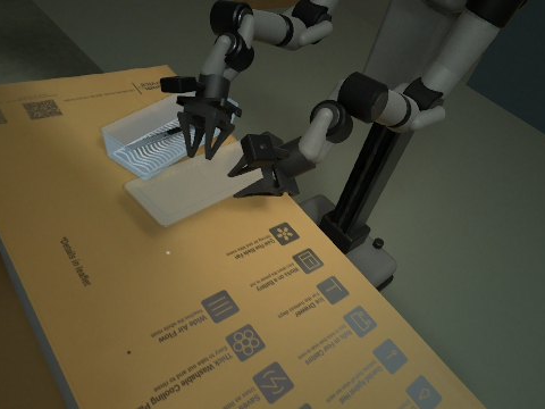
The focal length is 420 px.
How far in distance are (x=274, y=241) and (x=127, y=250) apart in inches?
9.73

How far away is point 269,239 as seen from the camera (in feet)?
2.552

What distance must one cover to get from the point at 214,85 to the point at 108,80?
0.390 meters

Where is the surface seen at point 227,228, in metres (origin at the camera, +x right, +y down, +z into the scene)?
(-0.080, 0.044, 0.774)

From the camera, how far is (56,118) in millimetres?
879

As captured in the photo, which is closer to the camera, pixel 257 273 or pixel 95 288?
pixel 95 288

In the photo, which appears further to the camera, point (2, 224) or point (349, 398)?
point (2, 224)

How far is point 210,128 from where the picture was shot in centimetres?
73.2

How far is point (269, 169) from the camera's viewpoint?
66.6 cm

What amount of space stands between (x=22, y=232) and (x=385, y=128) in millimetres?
974

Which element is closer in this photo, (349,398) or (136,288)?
(349,398)

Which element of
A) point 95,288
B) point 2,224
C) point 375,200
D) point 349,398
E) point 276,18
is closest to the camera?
point 349,398

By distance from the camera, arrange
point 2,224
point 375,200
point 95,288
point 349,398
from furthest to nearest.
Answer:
point 375,200 > point 2,224 > point 95,288 > point 349,398

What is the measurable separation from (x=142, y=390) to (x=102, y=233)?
0.269 meters

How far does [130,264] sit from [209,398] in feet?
0.799

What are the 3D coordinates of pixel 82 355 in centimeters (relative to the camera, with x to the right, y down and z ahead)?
(-24.6, 19.6, 57.2)

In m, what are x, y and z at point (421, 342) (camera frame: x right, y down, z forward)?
(0.249, 0.230, 0.689)

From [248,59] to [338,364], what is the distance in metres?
0.533

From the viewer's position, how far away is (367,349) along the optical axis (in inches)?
25.98

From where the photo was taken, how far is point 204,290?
676mm

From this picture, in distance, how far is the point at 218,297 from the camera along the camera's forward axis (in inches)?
26.47

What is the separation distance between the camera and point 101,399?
1.768 feet

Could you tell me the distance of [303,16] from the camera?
0.947 m
